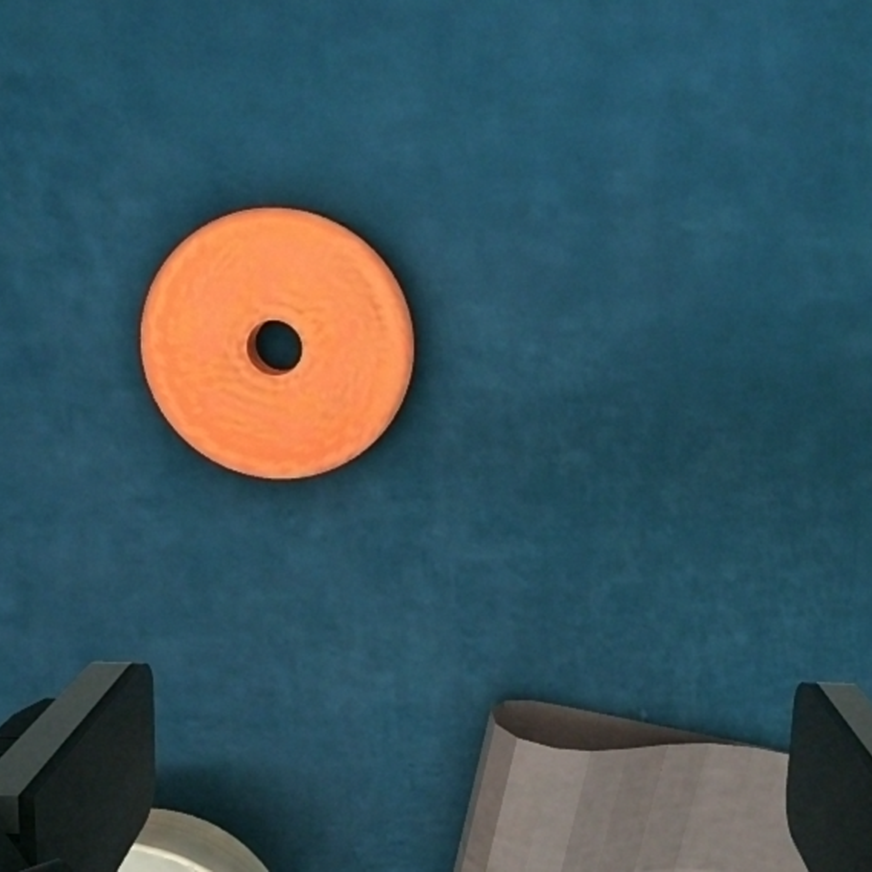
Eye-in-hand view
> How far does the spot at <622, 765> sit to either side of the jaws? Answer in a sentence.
The side-to-side move that centers the gripper on the spot at <622, 765> is 4.6 centimeters right.
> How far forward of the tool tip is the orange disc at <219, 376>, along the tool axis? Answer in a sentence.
Counting only the direction the gripper points, the orange disc at <219, 376> is ahead of the jaw tips by 19.7 centimeters.
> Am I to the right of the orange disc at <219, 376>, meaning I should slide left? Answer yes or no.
Yes.
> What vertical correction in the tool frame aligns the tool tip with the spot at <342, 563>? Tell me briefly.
You'd move 4.2 centimeters down.
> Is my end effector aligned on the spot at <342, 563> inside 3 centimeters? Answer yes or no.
No.
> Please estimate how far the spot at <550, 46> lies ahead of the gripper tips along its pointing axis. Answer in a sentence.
The approach depth from the fingertips to the spot at <550, 46> is about 20.7 centimeters.
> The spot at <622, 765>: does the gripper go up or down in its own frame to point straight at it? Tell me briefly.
Go down.
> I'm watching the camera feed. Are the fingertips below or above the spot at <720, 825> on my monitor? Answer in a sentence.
The fingertips appear above the spot at <720, 825> in the photo.
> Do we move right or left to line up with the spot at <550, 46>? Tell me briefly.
Measured against the claw, the spot at <550, 46> lies right.
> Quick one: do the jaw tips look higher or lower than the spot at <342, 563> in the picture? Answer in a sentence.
In the picture, the jaw tips appear lower than the spot at <342, 563>.
